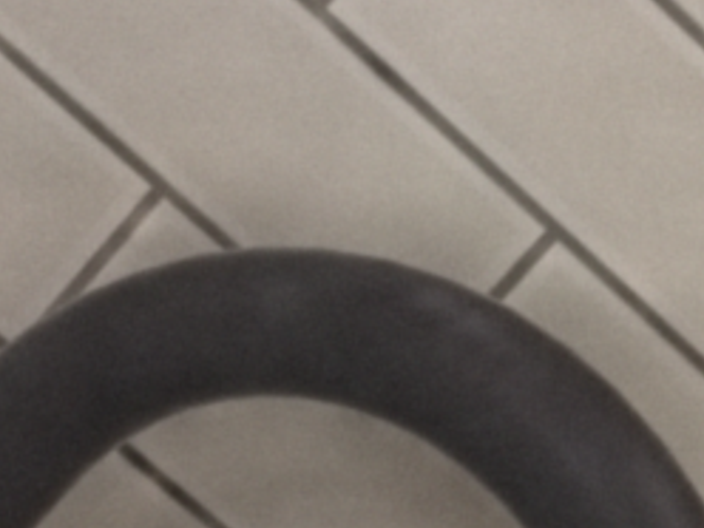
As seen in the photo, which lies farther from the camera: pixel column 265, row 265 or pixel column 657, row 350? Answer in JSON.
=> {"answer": "pixel column 657, row 350"}
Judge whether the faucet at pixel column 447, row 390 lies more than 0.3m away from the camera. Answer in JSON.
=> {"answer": false}
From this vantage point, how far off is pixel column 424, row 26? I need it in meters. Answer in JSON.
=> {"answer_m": 0.191}
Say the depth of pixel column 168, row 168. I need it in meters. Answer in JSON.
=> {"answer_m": 0.203}
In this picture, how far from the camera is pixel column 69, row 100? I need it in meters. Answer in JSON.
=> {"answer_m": 0.205}
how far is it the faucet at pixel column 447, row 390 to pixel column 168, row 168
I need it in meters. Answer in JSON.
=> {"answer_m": 0.079}
